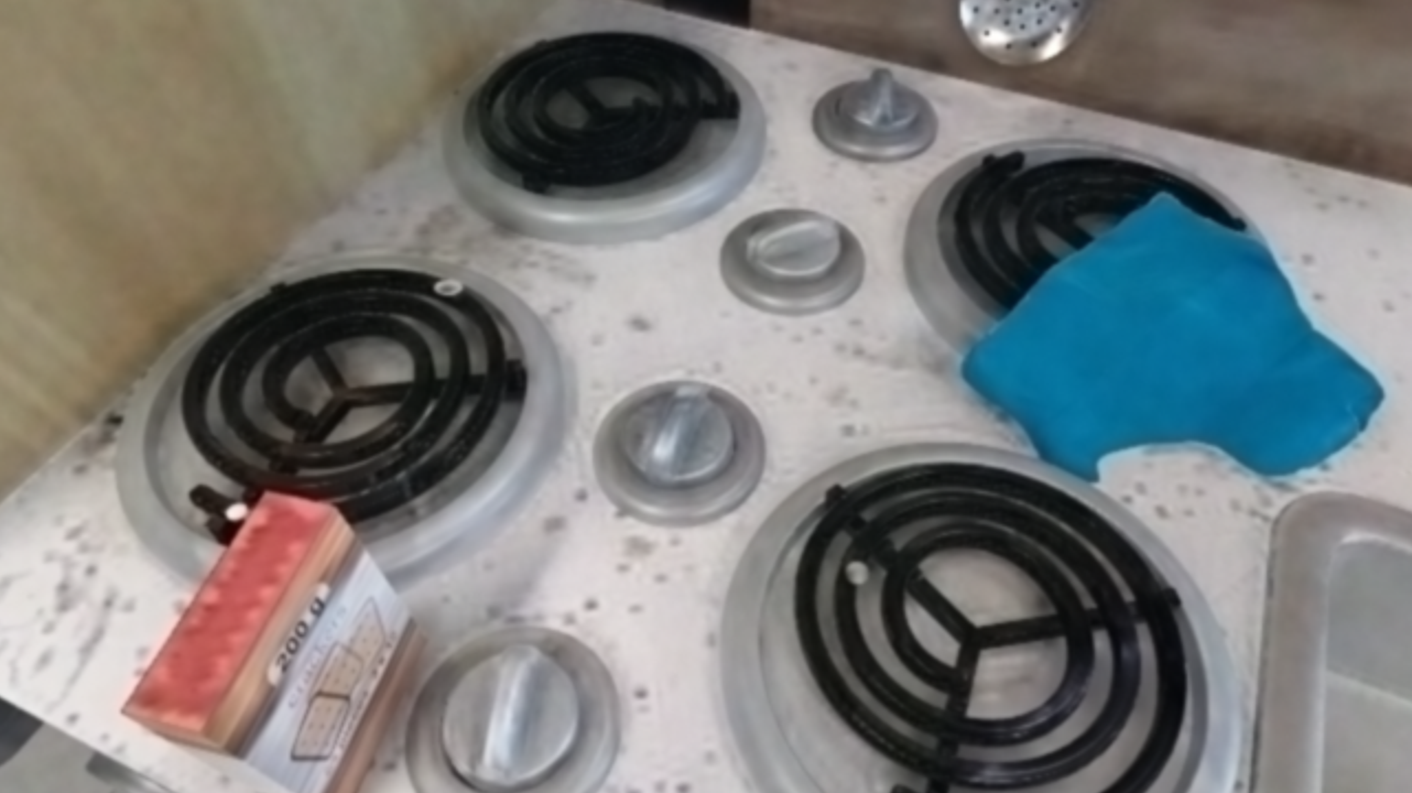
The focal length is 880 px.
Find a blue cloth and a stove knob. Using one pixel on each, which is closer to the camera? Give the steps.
Blue cloth: at (1133, 318), depth: about 27.4 cm
Stove knob: at (520, 701), depth: about 21.1 cm
Comparison: 21.1 < 27.4
Answer: stove knob
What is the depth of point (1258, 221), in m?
0.345
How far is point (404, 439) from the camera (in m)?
0.257
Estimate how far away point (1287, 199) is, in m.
0.353
